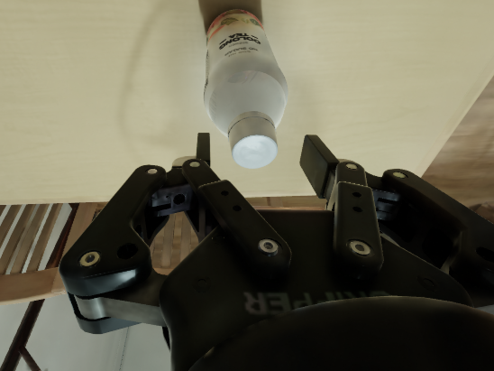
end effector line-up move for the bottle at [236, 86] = Left by 0.010 m, up by 0.030 m
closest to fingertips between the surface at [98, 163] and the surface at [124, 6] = The surface at [124, 6]
